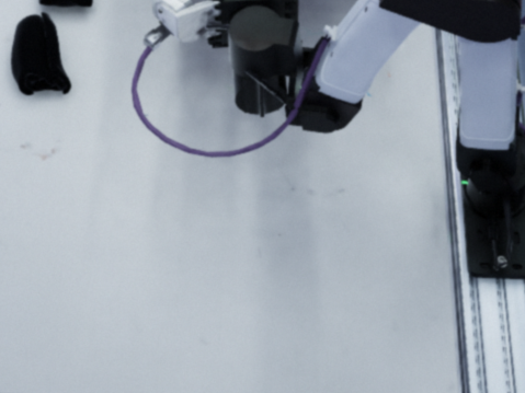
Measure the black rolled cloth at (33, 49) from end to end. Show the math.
Real size: about 9.2 cm
Edges: (25, 17), (44, 89)
Apparent size = sqrt((44 - 25)^2 + (89 - 17)^2) = 74 px
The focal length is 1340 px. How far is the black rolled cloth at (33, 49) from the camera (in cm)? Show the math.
Distance from the camera = focal length * real size / apparent size = 1340 * 9.2 / 74 = 166.6 cm
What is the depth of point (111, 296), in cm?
146.6
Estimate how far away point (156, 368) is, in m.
1.414
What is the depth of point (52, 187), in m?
1.550
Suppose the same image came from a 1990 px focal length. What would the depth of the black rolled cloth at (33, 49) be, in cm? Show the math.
Distance from the camera = focal length * real size / apparent size = 1990 * 9.2 / 74 = 247.4 cm
